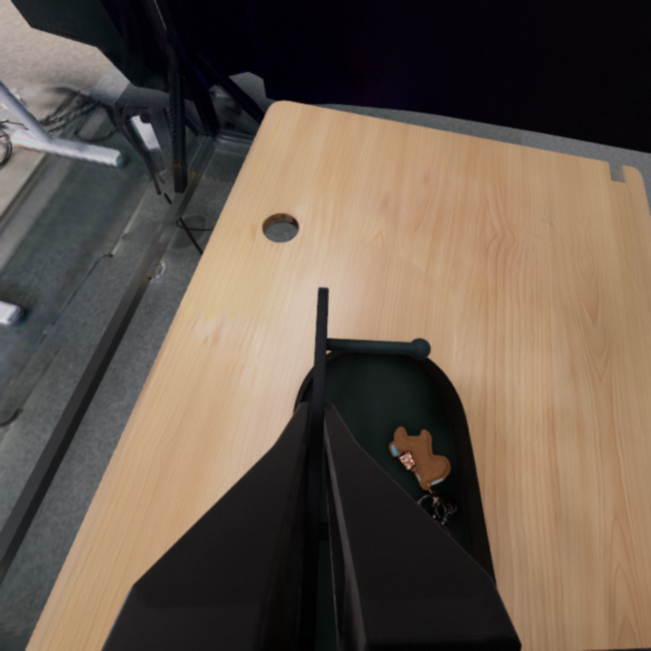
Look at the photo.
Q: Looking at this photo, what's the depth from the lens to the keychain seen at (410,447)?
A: 26.3 centimetres.
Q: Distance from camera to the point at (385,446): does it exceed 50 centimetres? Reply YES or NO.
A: NO.
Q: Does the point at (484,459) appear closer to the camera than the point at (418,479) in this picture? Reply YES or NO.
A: NO.
